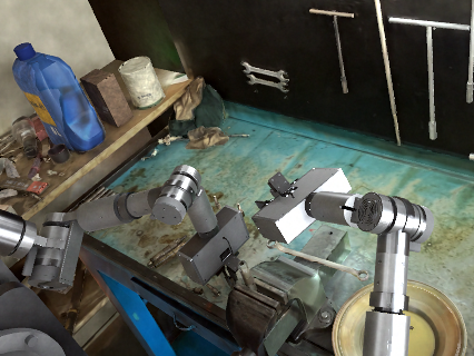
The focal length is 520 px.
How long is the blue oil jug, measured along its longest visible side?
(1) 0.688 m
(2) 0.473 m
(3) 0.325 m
3
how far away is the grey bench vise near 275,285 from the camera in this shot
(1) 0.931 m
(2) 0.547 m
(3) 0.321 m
1
